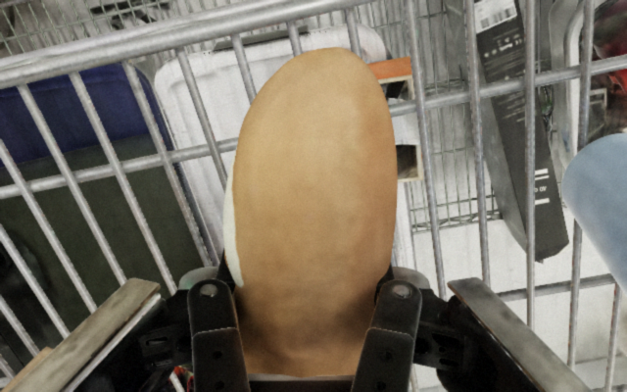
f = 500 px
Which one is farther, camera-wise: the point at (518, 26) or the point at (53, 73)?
The point at (518, 26).

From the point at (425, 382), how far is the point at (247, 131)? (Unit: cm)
134.0 cm.

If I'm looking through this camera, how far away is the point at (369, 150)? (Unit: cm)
13.2 cm.

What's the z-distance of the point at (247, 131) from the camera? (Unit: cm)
13.9 cm.

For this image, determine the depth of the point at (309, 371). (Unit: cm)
15.3 cm.

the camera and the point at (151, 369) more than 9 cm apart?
Yes.

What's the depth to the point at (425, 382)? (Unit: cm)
133.5 cm.

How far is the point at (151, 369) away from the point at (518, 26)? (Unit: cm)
62.5 cm.

